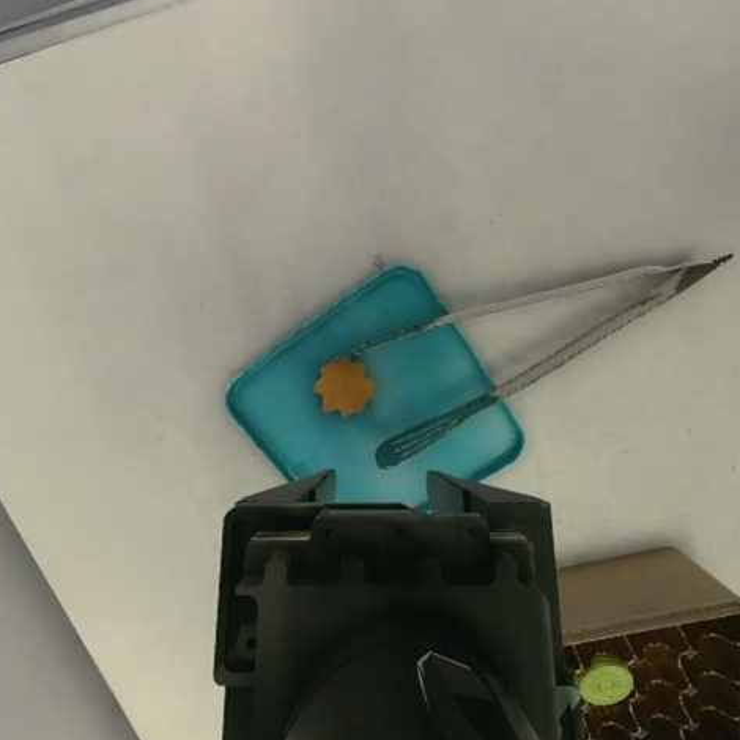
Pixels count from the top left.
Query: Check whether the distance from the camera to the brown box at <624, 594> exceeds 19 cm. Reply YES or NO.
Result: YES
Query: Estimate the distance between the camera and the orange flower shaped cookie at <337, 391>. [centimeters] Roughly is fine. Tell me briefly.
Result: Roughly 23 cm.
Query: Measure how far the brown box at <624, 594> and point <496, 595> are from each other. [centimeters] Roughly is fine. Tell me briefly.
Result: Somewhere around 28 cm.
